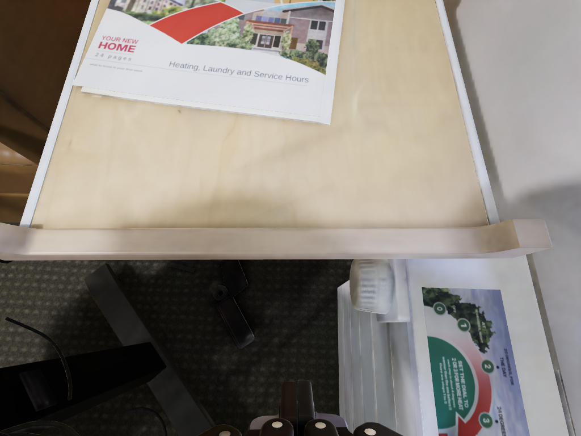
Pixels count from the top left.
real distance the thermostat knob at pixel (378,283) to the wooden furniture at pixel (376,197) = 11.5 cm.
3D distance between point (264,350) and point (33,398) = 54.7 cm.
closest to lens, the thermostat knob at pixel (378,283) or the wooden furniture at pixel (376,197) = The wooden furniture.
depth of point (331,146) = 23.4 cm.
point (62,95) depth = 25.1 cm.
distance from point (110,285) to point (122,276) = 8.7 cm.
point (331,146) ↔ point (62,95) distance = 23.4 cm.
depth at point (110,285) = 80.5 cm.
